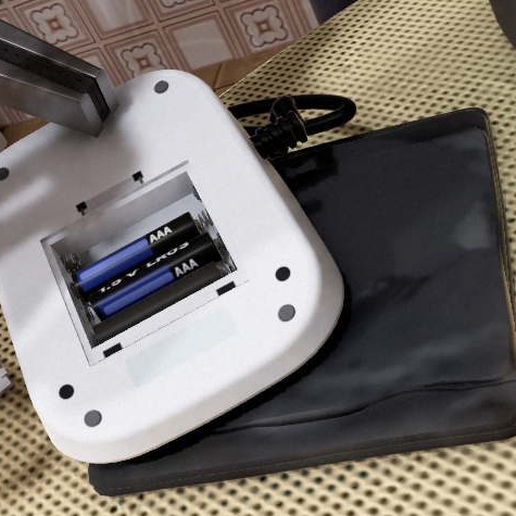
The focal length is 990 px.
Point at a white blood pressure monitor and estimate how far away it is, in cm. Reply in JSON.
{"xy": [54, 235], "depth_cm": 32.1}
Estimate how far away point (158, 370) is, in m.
0.29
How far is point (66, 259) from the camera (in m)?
0.32
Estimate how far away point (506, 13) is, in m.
0.37
